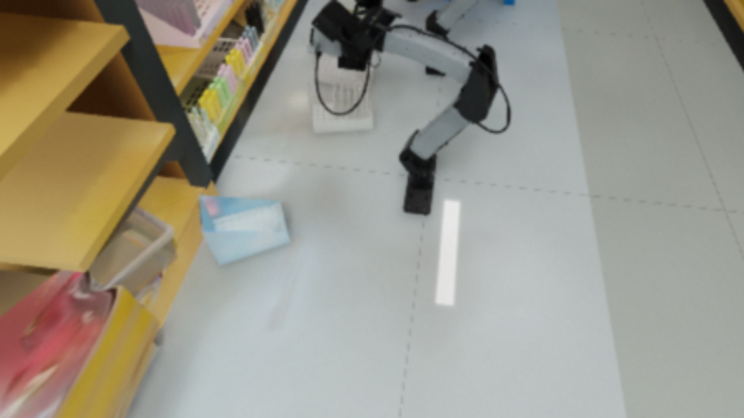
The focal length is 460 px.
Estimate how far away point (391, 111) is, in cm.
141.6
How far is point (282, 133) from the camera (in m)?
1.334
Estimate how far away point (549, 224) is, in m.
1.171
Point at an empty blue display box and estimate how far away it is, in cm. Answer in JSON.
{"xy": [244, 228], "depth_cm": 107.1}
